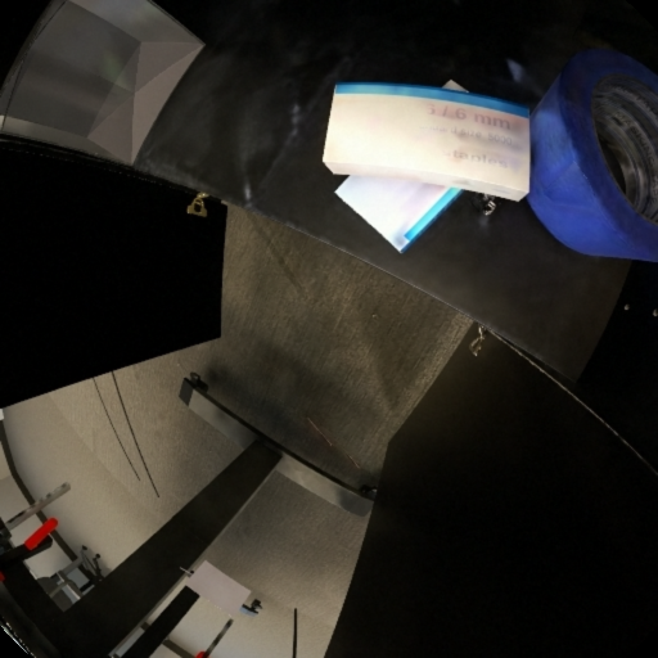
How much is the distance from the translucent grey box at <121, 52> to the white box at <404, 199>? 0.271 m.
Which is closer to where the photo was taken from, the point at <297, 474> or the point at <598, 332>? The point at <598, 332>.
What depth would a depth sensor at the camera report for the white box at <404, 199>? 0.160 m.
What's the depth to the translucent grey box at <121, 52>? 0.137 m.
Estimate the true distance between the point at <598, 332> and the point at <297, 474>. 0.714 m.
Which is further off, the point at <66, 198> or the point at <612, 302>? The point at <66, 198>.
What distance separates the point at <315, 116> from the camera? 0.185 m.
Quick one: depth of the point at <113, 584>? 0.244 m.
